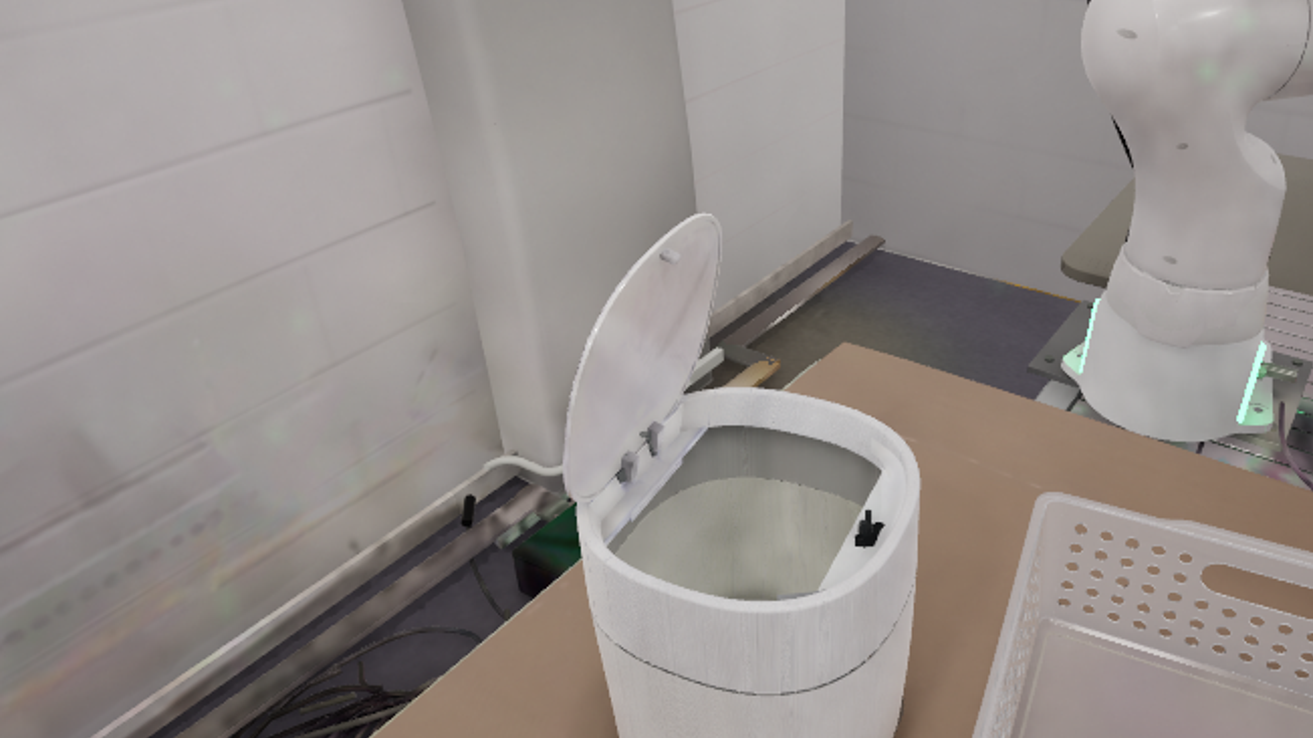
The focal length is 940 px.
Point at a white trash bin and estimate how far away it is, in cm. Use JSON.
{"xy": [725, 611], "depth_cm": 32.6}
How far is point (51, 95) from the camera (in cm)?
115.8
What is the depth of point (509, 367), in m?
1.845
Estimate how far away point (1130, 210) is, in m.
1.373
